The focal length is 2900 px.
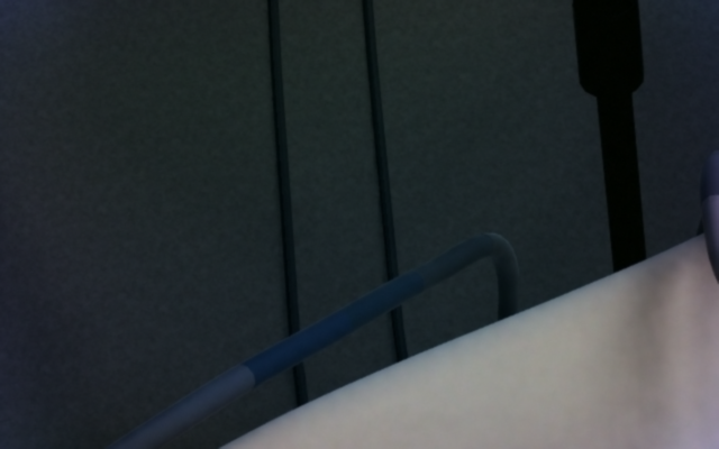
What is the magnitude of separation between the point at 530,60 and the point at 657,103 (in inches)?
2.68

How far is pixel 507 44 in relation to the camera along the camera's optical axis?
57.88 inches

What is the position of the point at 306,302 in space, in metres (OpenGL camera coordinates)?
(-0.026, -0.038, -1.397)

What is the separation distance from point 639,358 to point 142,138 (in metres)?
0.92

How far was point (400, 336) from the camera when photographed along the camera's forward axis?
4.532 ft

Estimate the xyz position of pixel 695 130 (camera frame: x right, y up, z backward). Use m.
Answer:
(0.168, 0.047, -1.445)

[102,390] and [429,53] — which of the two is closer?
[102,390]

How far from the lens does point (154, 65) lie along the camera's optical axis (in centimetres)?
146.4

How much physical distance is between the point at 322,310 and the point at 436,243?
66 millimetres

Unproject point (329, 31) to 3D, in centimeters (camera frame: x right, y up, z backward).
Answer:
(-1.5, 9.8, -147.4)

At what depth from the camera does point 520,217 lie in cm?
142.0

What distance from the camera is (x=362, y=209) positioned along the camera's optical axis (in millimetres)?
1422

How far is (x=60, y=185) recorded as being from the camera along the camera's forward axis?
142.9cm

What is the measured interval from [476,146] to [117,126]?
180 millimetres

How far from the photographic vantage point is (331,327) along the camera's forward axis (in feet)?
1.86

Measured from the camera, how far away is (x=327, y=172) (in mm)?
1433

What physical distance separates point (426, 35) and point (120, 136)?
0.16m

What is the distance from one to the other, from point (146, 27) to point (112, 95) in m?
0.04

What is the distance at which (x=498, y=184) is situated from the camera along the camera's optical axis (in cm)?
142.9

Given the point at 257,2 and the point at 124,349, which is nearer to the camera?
the point at 124,349
